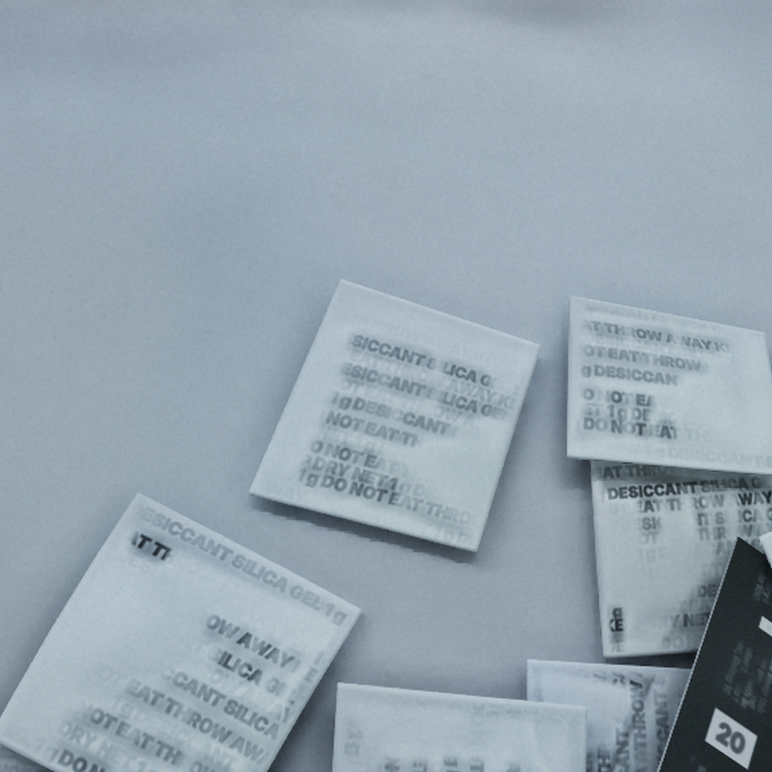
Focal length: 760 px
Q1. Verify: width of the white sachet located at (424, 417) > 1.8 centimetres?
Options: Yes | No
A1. Yes

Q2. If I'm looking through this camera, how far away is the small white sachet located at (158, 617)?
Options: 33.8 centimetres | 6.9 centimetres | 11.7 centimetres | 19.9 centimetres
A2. 11.7 centimetres

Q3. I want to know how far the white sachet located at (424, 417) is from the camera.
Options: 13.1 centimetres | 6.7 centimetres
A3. 13.1 centimetres

